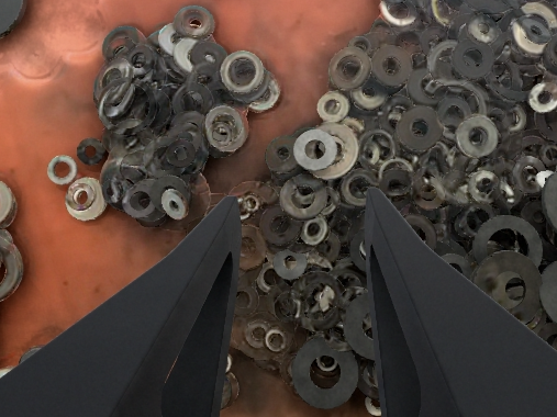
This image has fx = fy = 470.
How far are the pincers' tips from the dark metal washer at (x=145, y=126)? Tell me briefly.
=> Around 3.4 inches to the dark metal washer at (x=145, y=126).
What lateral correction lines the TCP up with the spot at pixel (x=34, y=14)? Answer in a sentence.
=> I'd say 4.4 inches left.
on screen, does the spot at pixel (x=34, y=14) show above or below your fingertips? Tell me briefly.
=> In the photo, the spot at pixel (x=34, y=14) is above the fingertips.
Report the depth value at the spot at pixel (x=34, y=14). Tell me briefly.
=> 7.7 inches.
